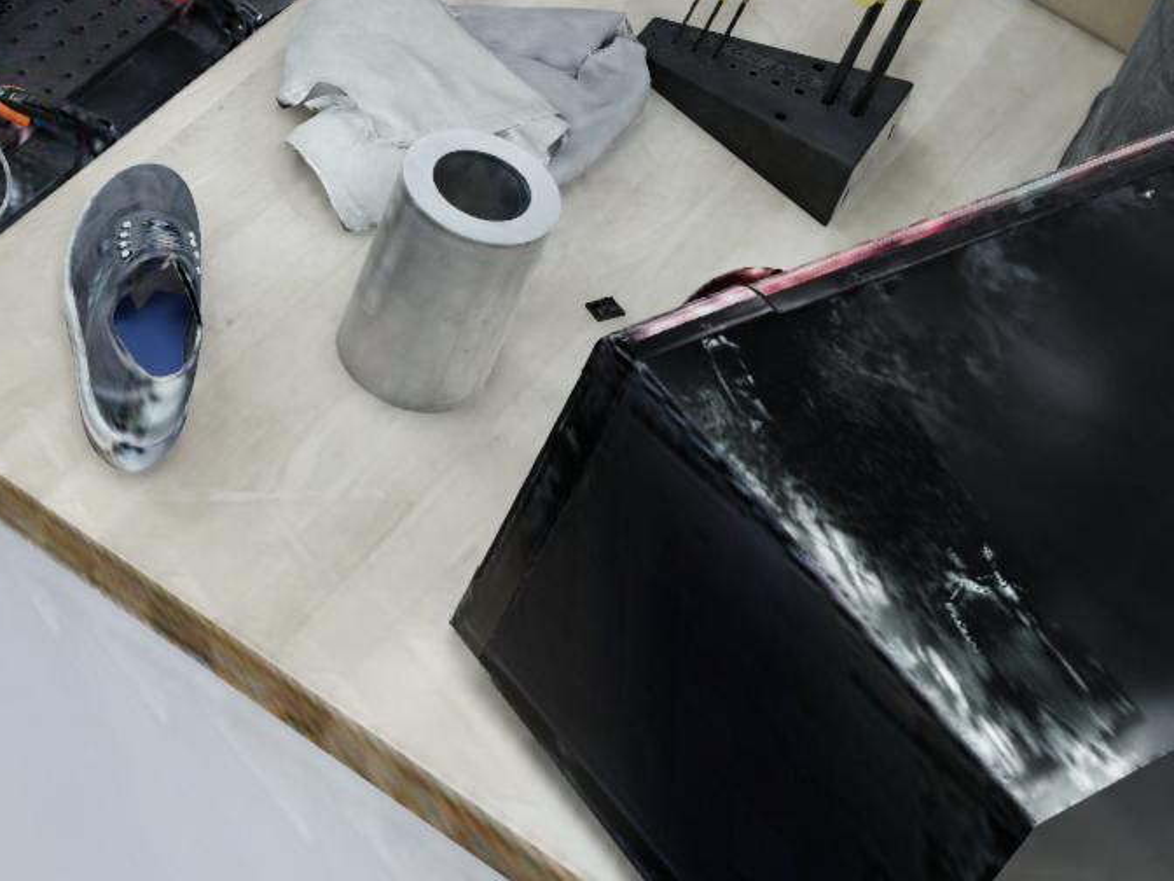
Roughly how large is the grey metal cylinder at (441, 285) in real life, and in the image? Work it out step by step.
True size ≈ 18.3 cm
Edges: (393, 407), (501, 138)
Size in pixels = √((501 − 393)² + (407 − 138)²) = 290 px
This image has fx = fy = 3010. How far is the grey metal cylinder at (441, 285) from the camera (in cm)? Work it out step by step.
Depth = focal length × true size ÷ size in pixels = 3010 × 18.3 ÷ 290 = 189.9 cm
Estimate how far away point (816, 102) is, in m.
2.180
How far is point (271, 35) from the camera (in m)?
2.137
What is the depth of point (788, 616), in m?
1.508
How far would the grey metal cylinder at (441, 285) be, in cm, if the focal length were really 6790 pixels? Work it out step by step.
Depth = focal length × true size ÷ size in pixels = 6790 × 18.3 ÷ 290 = 428.5 cm
